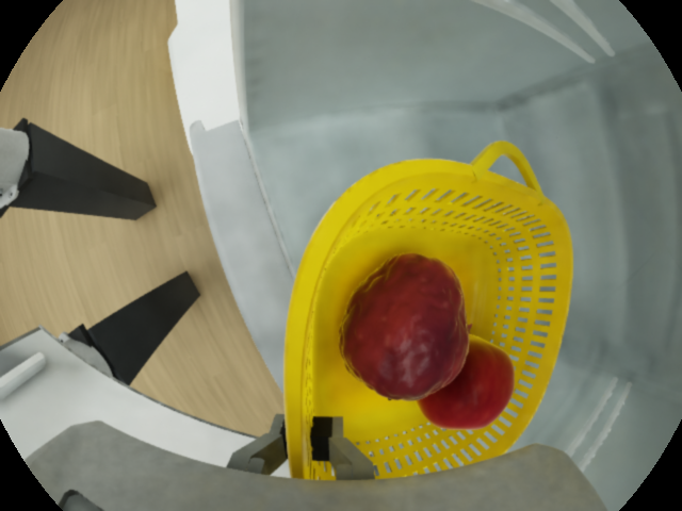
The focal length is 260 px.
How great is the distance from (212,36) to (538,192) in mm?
754

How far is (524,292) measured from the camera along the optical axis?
0.543 ft

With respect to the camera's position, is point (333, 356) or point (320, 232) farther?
point (333, 356)

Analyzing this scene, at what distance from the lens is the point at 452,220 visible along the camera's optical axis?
0.138m

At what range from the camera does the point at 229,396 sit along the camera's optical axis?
1.234m

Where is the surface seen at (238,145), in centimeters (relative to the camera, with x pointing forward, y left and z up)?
(24.7, 11.0, 11.8)

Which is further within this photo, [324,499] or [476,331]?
[476,331]

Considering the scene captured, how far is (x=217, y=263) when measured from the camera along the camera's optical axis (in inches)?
46.51

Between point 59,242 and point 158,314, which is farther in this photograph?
point 59,242

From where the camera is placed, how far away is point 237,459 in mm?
72

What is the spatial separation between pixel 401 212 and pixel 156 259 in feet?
4.418

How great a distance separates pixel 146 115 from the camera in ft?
3.187

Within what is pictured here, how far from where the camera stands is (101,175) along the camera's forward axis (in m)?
0.565

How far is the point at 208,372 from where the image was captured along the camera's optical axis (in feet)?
3.904

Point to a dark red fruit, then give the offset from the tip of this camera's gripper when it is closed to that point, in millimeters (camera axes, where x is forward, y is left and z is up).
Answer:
[394, 353], offset (-9, -38, 43)

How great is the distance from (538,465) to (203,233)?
1.336 meters

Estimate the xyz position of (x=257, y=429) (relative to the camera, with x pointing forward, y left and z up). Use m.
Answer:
(1.295, 0.514, -1.070)

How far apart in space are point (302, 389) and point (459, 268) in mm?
160
